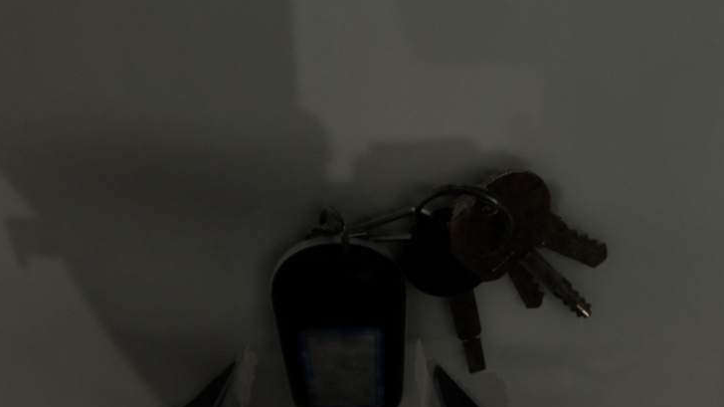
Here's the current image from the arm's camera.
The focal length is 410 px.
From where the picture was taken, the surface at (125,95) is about 92 mm away.
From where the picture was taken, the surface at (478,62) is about 93 mm away.
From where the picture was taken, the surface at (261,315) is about 115 mm away.
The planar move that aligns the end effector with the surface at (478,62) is 37 mm right and 79 mm up.
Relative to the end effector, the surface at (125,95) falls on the left.
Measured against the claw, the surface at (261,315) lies left.
